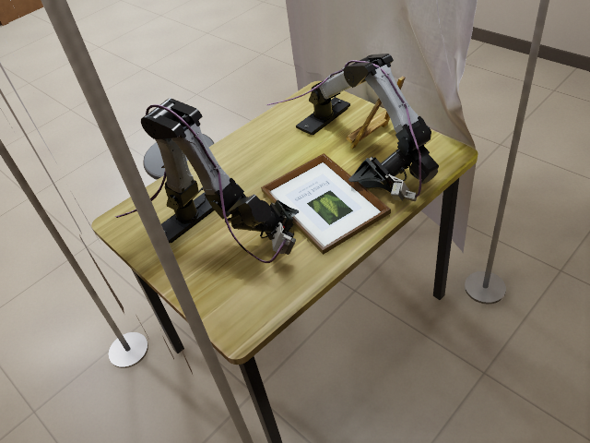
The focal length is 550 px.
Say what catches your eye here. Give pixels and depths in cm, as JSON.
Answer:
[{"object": "light wooden easel", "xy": [379, 119], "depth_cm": 180.6}]

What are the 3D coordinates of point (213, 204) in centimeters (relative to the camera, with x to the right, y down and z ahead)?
(-21.0, -4.4, 140.5)

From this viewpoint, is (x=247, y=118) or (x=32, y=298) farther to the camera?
(x=247, y=118)

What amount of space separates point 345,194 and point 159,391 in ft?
3.56

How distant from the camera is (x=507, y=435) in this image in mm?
1817

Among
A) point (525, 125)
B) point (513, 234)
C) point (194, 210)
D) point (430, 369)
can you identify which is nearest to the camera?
point (194, 210)

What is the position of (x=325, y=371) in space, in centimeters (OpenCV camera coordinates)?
(11.6, 56.5, 206.0)

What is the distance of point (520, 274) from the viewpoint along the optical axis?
226.1cm

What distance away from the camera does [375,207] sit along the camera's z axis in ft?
5.18

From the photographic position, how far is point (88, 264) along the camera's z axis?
102.31 inches

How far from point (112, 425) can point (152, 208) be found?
1.58 meters

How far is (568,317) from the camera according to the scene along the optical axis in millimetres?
2095

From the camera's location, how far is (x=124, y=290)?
245.9cm

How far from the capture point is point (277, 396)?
2.01 meters

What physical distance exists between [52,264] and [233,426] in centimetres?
128.0

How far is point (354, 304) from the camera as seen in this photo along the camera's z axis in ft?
7.41

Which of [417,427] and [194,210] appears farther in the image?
[417,427]

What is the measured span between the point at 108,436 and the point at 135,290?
66.4cm
